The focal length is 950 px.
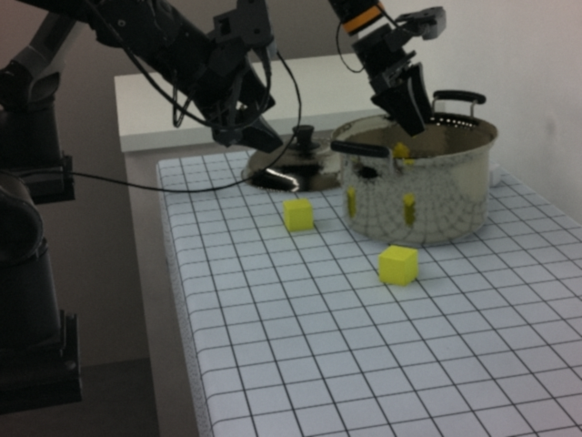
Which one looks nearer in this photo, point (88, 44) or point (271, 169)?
point (271, 169)

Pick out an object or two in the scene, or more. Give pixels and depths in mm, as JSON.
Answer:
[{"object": "silver pot", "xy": [395, 164], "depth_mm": 1161}, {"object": "yellow block", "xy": [296, 222], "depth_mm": 1278}]

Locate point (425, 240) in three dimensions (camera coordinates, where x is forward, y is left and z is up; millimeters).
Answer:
(1201, -170, -28)

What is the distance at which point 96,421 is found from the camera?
224.7 cm

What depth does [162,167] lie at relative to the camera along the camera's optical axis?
1.590 meters

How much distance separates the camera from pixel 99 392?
2.371 meters

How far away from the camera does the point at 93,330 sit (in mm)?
2470

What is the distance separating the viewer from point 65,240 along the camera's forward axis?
2374 millimetres

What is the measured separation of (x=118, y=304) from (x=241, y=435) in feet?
5.485

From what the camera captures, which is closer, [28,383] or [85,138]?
[28,383]

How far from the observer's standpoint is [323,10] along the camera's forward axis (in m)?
2.294

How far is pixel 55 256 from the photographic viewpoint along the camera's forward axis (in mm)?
2382

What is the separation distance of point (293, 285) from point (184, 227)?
10.26 inches

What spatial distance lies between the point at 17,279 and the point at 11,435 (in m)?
1.498

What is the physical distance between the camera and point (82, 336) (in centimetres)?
247.1

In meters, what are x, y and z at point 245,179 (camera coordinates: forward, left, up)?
(1.431, 0.068, 0.058)

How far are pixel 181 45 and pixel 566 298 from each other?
1.679 feet

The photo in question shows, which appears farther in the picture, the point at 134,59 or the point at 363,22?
the point at 363,22
